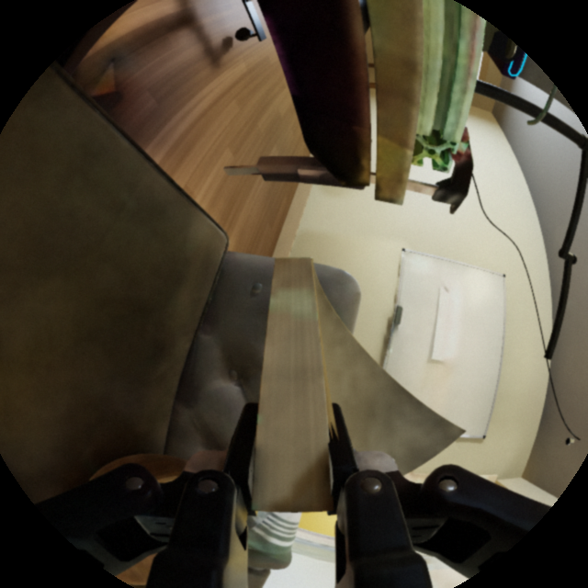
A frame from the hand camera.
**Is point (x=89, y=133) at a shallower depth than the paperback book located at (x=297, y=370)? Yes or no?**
no

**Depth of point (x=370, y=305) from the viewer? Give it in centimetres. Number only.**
147.1

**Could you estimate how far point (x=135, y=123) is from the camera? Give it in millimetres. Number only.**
481

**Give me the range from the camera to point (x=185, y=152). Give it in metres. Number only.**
0.733

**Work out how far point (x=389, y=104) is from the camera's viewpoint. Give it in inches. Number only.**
4.0

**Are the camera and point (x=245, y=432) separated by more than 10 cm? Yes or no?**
no

